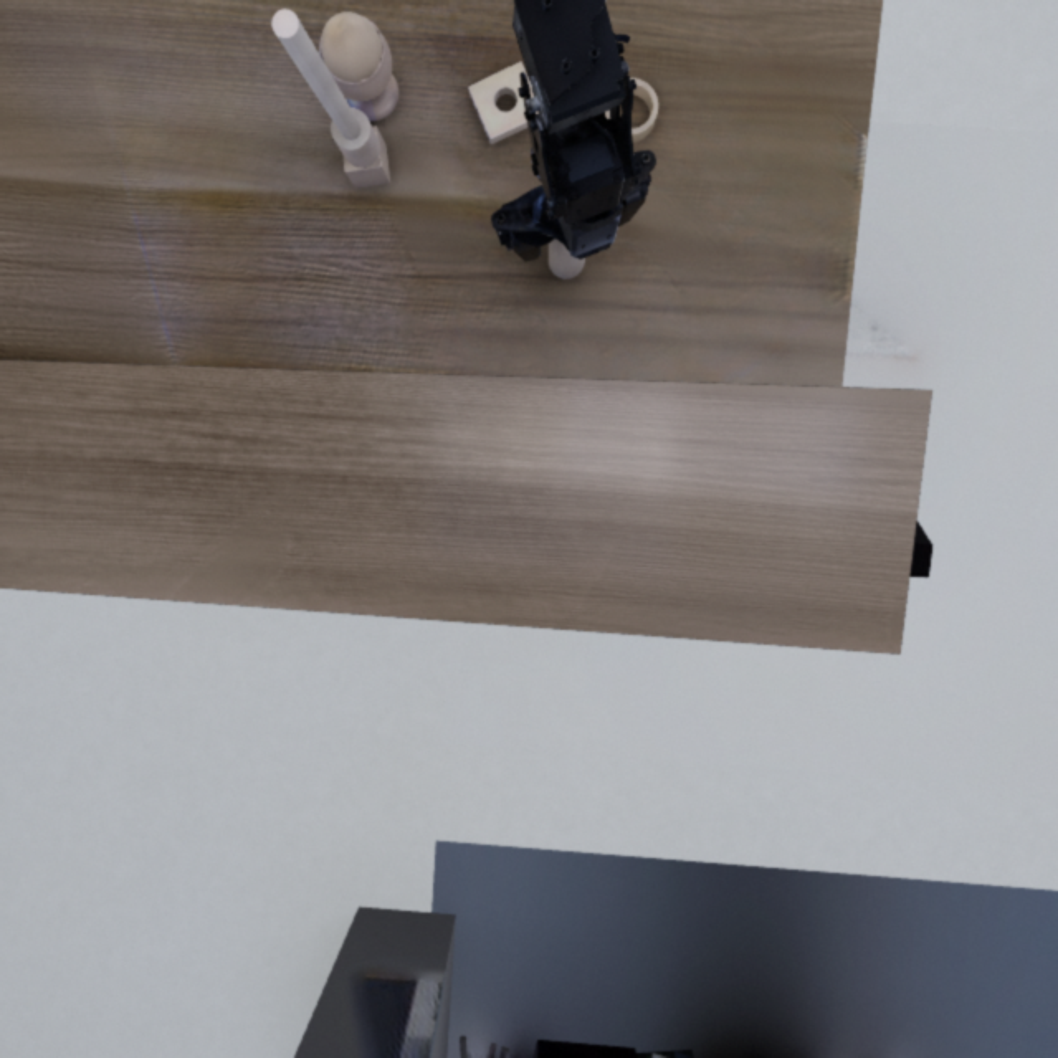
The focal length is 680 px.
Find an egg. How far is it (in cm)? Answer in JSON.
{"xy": [354, 47], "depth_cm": 46.2}
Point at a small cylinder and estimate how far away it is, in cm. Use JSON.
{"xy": [354, 151], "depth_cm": 48.5}
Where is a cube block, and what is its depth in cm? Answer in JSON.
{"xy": [372, 171], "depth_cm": 51.7}
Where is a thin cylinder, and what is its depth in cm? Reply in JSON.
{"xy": [313, 66], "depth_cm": 39.5}
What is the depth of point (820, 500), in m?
0.422
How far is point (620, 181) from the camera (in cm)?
32.6
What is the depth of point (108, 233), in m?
0.552
